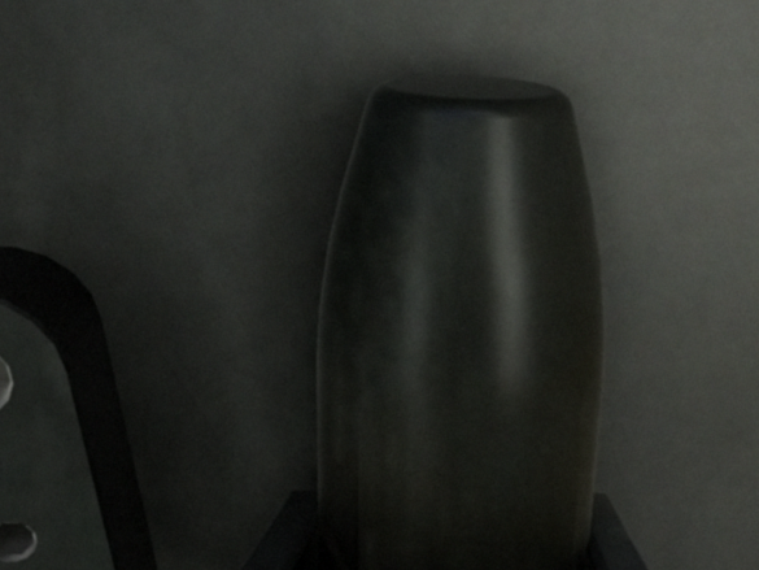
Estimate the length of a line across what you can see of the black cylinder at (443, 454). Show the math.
Real span ≈ 3.6 cm
Edges: (318, 450), (596, 459)
Span in the image = √((596 - 318)² + (459 - 450)²) = 278 px
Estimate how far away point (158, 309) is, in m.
0.12
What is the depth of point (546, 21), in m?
0.12
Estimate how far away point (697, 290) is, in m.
0.14
